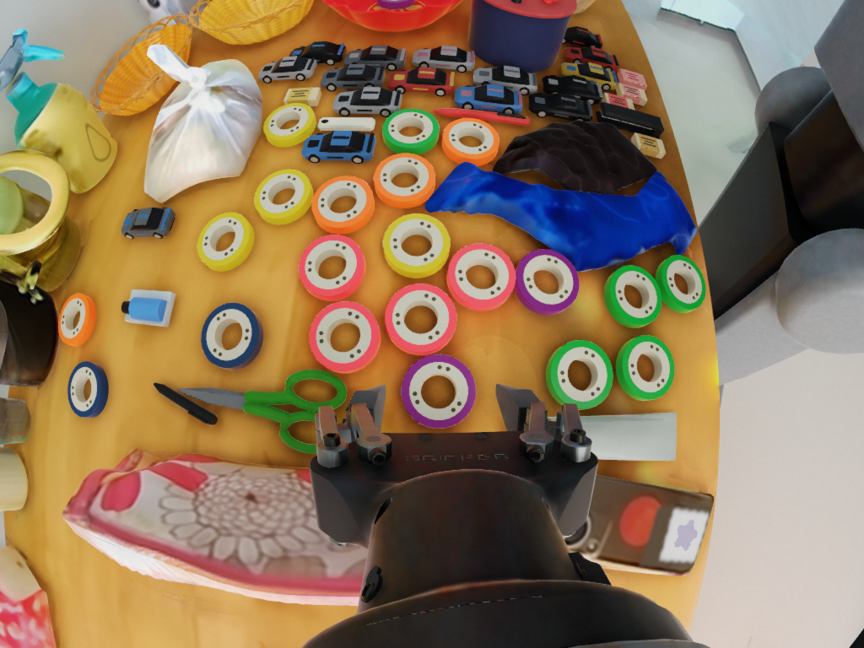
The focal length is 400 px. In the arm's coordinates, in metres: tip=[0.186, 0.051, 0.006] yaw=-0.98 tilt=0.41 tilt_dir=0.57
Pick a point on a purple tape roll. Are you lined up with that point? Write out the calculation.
Purple tape roll: pixel (414, 386)
Going straight down, the gripper lands at: (437, 395)
Offset right in the picture ≈ -0.016 m
Offset up in the picture ≈ 0.006 m
Picture right, in the arm's axes = (cos(yaw), sin(yaw)) = (cos(-0.98), sin(-0.98)) = (0.557, -0.830)
Picture up, in the arm's axes = (-sin(yaw), cos(yaw)) = (0.830, 0.557)
Move = offset right · picture right + offset up · picture up = -0.016 · (0.557, -0.830) + 0.006 · (0.830, 0.557) = (-0.004, 0.017) m
Goal = tip + move = (0.186, 0.051) + (-0.004, 0.017) = (0.182, 0.068) m
Length of the move = √((-0.004)² + 0.017²) = 0.017 m
Lined up (within 0.02 m)? 0.017 < 0.02, so yes
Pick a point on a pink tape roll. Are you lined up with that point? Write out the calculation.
Pink tape roll: pixel (469, 260)
Going straight down, the gripper lands at: (437, 395)
Offset right in the picture ≈ 0.026 m
Offset up in the picture ≈ 0.101 m
Picture right, in the arm's axes = (cos(yaw), sin(yaw)) = (cos(-0.98), sin(-0.98)) = (0.557, -0.830)
Picture up, in the arm's axes = (-sin(yaw), cos(yaw)) = (0.830, 0.557)
Move = offset right · picture right + offset up · picture up = 0.026 · (0.557, -0.830) + 0.101 · (0.830, 0.557) = (0.098, 0.035) m
Goal = tip + move = (0.186, 0.051) + (0.098, 0.035) = (0.284, 0.086) m
Length of the move = √(0.098² + 0.035²) = 0.104 m
Lined up (within 0.02 m)? 0.104 ≥ 0.02, so no
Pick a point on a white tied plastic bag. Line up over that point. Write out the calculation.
White tied plastic bag: pixel (227, 123)
Going straight down, the gripper lands at: (437, 395)
Offset right in the picture ≈ -0.190 m
Offset up in the picture ≈ 0.234 m
Picture right, in the arm's axes = (cos(yaw), sin(yaw)) = (cos(-0.98), sin(-0.98)) = (0.557, -0.830)
Picture up, in the arm's axes = (-sin(yaw), cos(yaw)) = (0.830, 0.557)
Move = offset right · picture right + offset up · picture up = -0.190 · (0.557, -0.830) + 0.234 · (0.830, 0.557) = (0.088, 0.288) m
Goal = tip + move = (0.186, 0.051) + (0.088, 0.288) = (0.274, 0.339) m
Length of the move = √(0.088² + 0.288²) = 0.301 m
Lined up before the move (within 0.02 m)? 0.301 ≥ 0.02, so no
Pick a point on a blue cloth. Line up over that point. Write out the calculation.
Blue cloth: pixel (661, 209)
Going straight down, the gripper lands at: (437, 395)
Offset right in the picture ≈ 0.209 m
Offset up in the picture ≈ 0.157 m
Picture right, in the arm's axes = (cos(yaw), sin(yaw)) = (cos(-0.98), sin(-0.98)) = (0.557, -0.830)
Picture up, in the arm's axes = (-sin(yaw), cos(yaw)) = (0.830, 0.557)
Move = offset right · picture right + offset up · picture up = 0.209 · (0.557, -0.830) + 0.157 · (0.830, 0.557) = (0.247, -0.086) m
Goal = tip + move = (0.186, 0.051) + (0.247, -0.086) = (0.433, -0.035) m
Length of the move = √(0.247² + (-0.086)²) = 0.262 m
Lined up before the move (within 0.02 m)? 0.262 ≥ 0.02, so no
